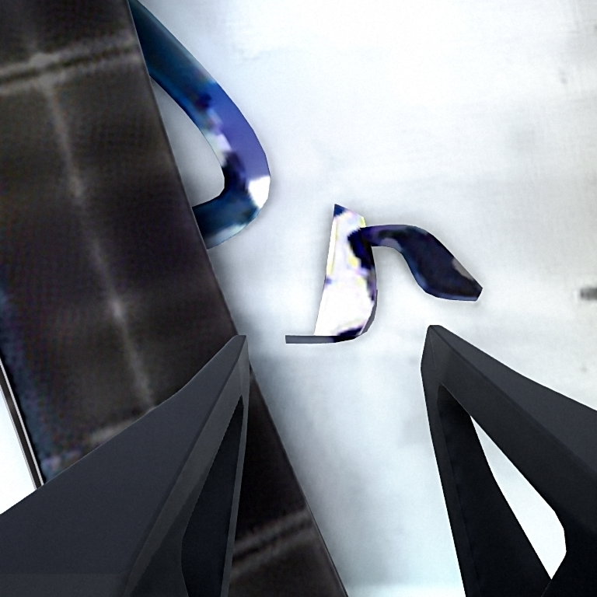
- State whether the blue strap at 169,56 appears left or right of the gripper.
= left
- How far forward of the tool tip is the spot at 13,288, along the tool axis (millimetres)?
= 24
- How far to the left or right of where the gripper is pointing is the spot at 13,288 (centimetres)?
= 9.1 left
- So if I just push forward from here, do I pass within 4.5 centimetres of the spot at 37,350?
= No.
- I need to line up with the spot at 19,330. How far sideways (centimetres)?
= 8.9 left
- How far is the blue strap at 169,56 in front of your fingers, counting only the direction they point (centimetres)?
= 9.5
